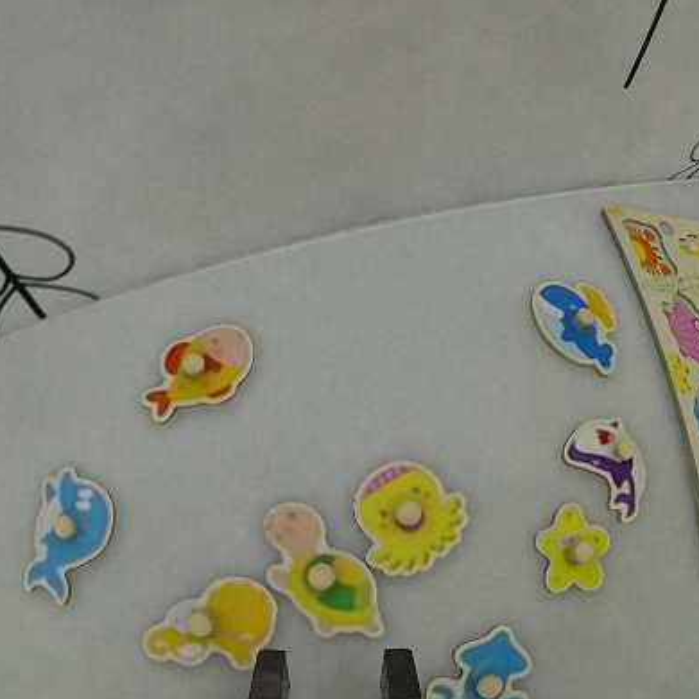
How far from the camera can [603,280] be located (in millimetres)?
297

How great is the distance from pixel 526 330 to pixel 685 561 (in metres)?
0.184

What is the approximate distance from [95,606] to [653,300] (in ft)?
1.339

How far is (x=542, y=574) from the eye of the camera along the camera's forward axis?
201 millimetres

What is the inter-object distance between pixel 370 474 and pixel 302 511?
40 millimetres

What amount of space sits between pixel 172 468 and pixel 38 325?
14.5cm

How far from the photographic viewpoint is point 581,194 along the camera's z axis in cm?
34.3

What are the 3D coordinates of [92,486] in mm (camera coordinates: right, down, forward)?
(-136, 72, 205)

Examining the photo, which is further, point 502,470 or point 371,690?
point 502,470

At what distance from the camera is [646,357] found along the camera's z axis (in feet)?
0.880

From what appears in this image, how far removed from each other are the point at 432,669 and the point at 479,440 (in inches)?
4.87

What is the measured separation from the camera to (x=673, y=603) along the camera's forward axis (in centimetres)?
19.0

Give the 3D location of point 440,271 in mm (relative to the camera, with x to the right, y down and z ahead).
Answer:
(59, -51, 288)

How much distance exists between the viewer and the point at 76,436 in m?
0.221

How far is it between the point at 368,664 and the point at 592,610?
4.87 inches

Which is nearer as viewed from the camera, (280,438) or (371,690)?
(371,690)

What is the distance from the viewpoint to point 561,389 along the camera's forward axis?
0.253 m

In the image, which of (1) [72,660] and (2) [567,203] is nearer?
(1) [72,660]

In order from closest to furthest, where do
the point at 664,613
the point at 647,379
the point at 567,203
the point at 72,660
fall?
the point at 72,660 < the point at 664,613 < the point at 647,379 < the point at 567,203

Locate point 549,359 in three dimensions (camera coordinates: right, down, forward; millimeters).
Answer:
(124, 6, 262)

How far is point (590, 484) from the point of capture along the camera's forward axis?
22.5cm

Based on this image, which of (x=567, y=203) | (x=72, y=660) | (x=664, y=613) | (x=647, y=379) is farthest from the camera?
(x=567, y=203)

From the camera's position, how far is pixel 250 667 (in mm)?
170
